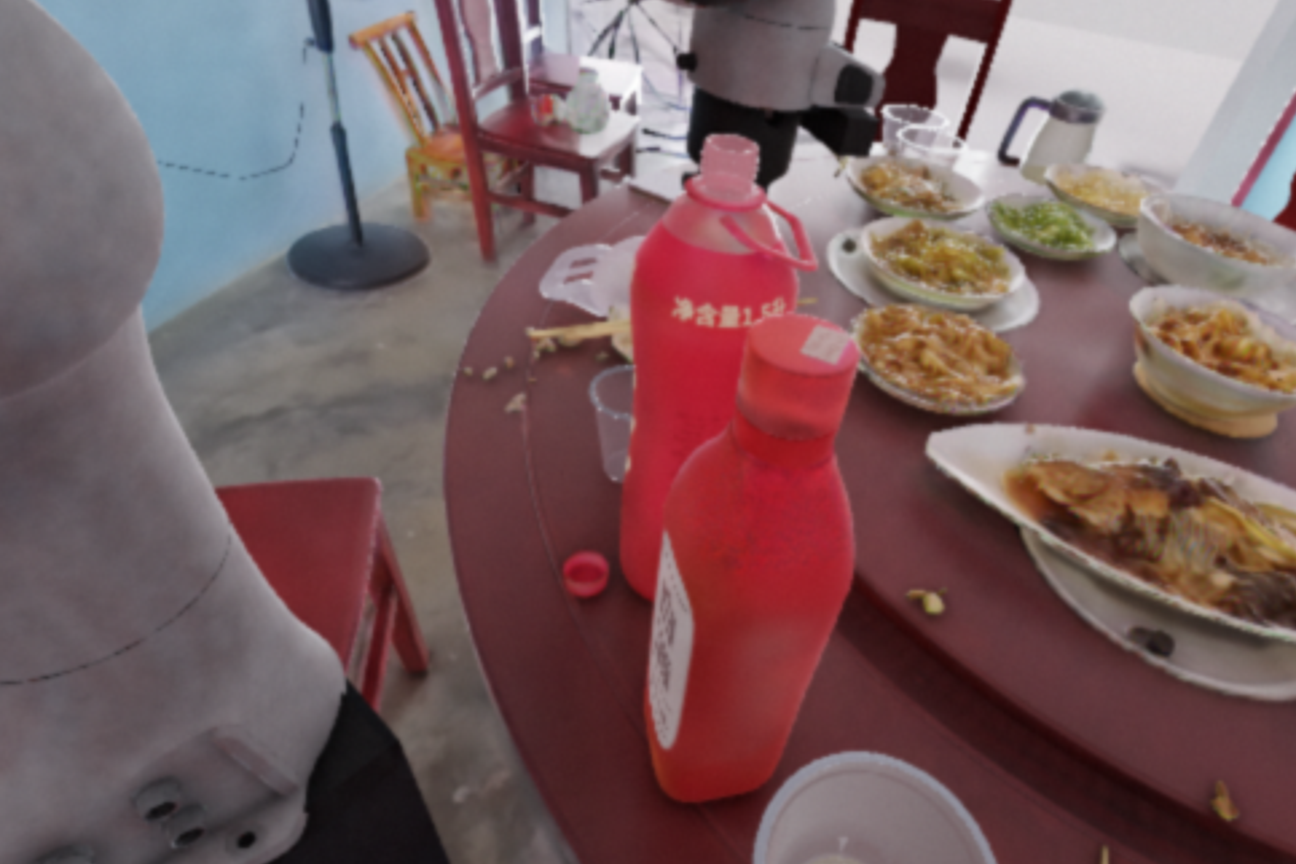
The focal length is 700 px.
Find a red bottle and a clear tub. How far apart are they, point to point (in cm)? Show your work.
Red bottle: at (723, 669), depth: about 31.1 cm
Clear tub: at (870, 833), depth: about 39.9 cm
Difference across the image: about 14.4 cm
Depth difference = 39.9 - 31.1 = 8.8 cm
Straight-line distance = sqrt(difference across the image^2 + depth difference^2) = sqrt(14.4^2 + 8.8^2) = 16.9 cm
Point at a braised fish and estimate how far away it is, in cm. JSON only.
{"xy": [1235, 548], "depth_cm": 54.6}
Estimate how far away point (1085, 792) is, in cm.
45.4
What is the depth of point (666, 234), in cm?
34.5
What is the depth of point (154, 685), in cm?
29.2
